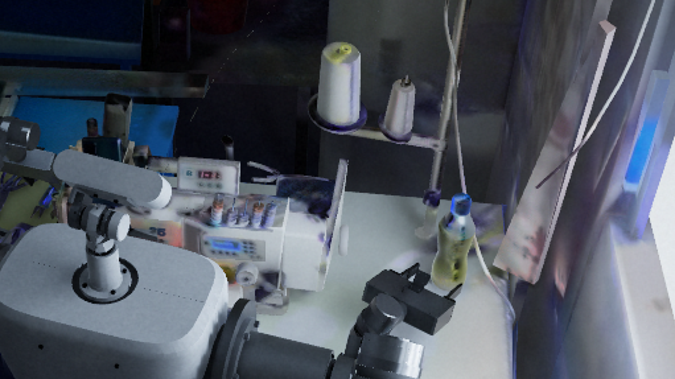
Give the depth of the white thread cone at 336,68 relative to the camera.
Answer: 2.31 m.
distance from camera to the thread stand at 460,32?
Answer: 2.24 m.
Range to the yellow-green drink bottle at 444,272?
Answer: 2.43 m.
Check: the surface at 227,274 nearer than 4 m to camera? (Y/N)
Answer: Y.
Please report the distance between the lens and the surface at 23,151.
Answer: 2.35 m.
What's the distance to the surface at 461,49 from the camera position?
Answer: 2.27 m.
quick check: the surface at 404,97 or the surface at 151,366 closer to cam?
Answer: The surface at 151,366.
